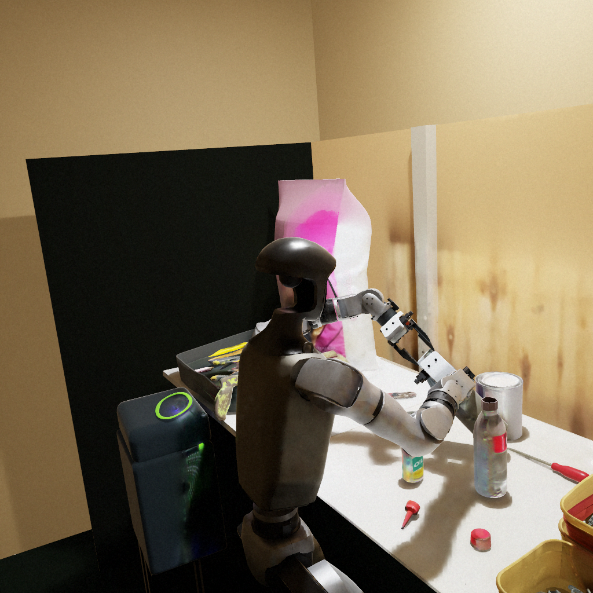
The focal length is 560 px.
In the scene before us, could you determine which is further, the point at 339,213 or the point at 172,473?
the point at 339,213

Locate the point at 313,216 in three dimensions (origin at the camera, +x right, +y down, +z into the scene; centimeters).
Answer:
(5.1, -24.1, 169.9)

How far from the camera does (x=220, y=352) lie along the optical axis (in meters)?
1.852

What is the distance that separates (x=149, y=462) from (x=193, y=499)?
175 mm

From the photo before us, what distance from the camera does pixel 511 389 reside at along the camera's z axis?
1.298 meters

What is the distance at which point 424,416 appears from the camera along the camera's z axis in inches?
37.65

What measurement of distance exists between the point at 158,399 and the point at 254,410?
2.487 feet

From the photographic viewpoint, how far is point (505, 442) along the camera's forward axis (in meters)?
1.095

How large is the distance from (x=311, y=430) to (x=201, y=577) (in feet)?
3.730

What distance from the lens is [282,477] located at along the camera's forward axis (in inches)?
37.89

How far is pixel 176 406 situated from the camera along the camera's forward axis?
5.300 feet

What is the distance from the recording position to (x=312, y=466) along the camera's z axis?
0.986 metres

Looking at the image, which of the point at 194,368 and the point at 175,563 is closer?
the point at 175,563

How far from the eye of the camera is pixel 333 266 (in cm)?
99.8

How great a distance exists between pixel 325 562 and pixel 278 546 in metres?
0.090

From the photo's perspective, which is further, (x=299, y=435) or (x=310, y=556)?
(x=310, y=556)

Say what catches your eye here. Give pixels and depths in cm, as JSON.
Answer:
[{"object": "grey bottle", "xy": [486, 424], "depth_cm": 108.7}, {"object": "red handled screwdriver", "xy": [577, 475], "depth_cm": 113.4}]

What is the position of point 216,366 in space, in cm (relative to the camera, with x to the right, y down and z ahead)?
(-26.5, 23.2, 187.8)
